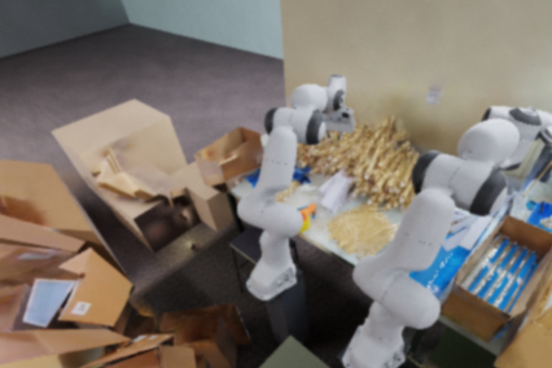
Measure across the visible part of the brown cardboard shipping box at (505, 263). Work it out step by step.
Physical span ≈ 43.8 cm
Endpoints: (467, 331), (529, 223)
Span in the image = √((529 - 467)² + (331 - 223)²) = 125 px
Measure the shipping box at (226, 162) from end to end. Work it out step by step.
Physical span ≈ 40.3 cm
Endpoints: (202, 178), (261, 141)
Span in the image = √((261 - 202)² + (178 - 141)²) = 70 px
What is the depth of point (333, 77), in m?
1.398
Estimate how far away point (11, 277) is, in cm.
174.1
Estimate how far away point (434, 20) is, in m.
1.381
